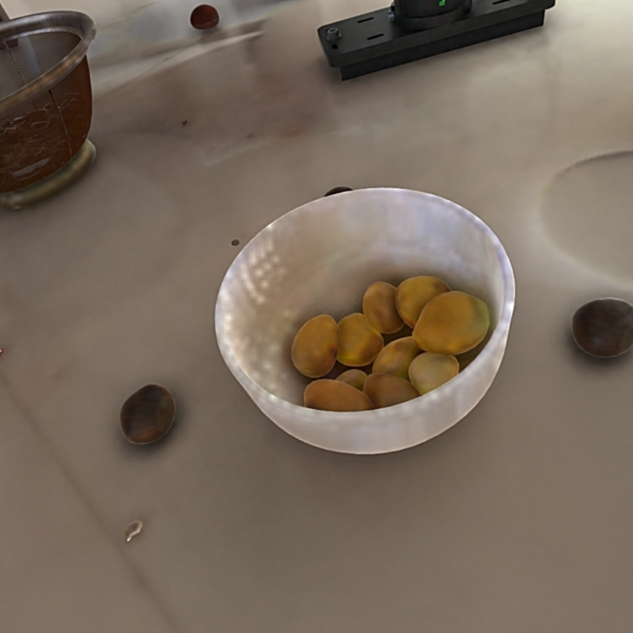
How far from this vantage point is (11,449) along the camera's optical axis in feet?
0.847

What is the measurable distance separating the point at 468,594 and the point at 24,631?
0.173 meters

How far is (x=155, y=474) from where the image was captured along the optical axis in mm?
231

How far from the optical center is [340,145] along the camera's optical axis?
36.3 cm

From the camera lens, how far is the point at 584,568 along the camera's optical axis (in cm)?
17.0

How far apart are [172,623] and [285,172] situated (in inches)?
10.97

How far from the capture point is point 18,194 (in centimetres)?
39.9

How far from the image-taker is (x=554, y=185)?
28.8 centimetres

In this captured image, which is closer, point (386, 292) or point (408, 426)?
point (408, 426)

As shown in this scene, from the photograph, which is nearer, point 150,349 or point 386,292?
point 386,292

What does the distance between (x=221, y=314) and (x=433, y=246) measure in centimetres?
10.1

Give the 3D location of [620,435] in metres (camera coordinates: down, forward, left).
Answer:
(0.048, 0.194, -0.122)

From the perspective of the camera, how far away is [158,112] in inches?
18.23

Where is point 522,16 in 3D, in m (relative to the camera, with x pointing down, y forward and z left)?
(-0.255, 0.402, -0.175)

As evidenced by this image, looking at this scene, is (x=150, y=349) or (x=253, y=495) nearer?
(x=253, y=495)

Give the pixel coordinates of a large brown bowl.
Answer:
(25, 136)

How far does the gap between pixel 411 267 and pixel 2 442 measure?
228mm

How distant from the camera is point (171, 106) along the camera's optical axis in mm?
466

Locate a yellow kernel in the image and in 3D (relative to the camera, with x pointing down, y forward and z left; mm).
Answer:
(442, 316), at (0, 197, -51)

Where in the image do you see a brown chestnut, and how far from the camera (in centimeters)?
[149, 404], 23.3 centimeters
